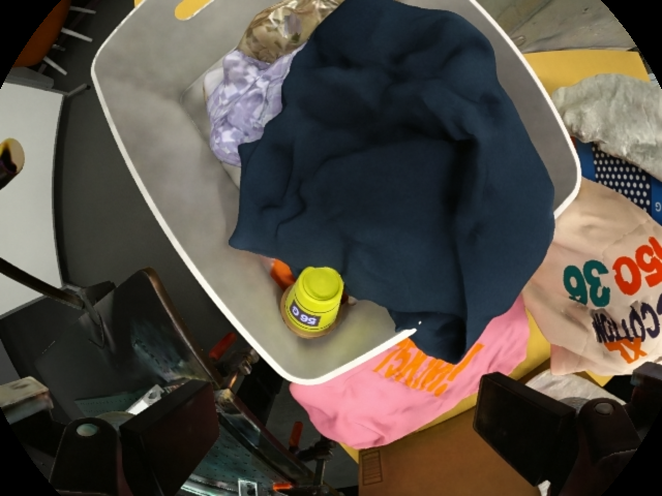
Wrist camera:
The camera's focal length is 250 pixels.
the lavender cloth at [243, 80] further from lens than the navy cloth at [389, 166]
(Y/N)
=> Y.
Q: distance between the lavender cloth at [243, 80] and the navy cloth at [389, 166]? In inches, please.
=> About 6.5 inches.
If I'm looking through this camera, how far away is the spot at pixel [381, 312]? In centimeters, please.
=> About 19.5 centimeters.
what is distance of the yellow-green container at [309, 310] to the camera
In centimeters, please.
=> About 18.1 centimeters.
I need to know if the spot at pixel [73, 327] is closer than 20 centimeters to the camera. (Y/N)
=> N.
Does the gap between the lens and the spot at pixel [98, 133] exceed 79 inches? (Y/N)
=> N.
